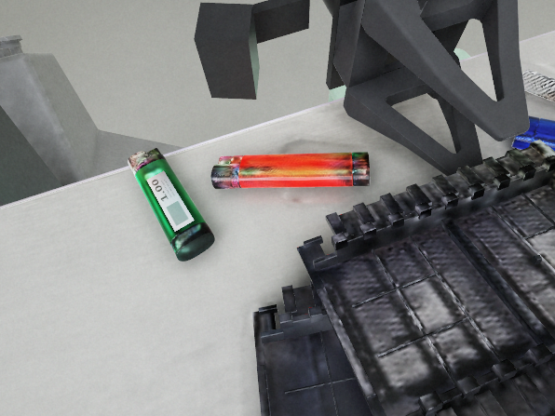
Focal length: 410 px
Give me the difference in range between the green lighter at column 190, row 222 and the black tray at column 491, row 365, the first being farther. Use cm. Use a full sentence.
The depth gap between the black tray at column 491, row 365 and the farther green lighter at column 190, row 222 is 7.3 centimetres.
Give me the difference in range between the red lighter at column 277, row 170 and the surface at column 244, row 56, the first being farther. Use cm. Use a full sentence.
The depth gap between the surface at column 244, row 56 and the farther red lighter at column 277, row 170 is 3.0 centimetres.
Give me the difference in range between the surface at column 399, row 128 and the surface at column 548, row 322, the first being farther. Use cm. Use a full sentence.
The depth gap between the surface at column 548, row 322 and the farther surface at column 399, row 128 is 7.0 centimetres.
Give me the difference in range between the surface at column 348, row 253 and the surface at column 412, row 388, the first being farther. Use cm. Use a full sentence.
The depth gap between the surface at column 412, row 388 and the farther surface at column 348, row 253 is 3.3 centimetres.
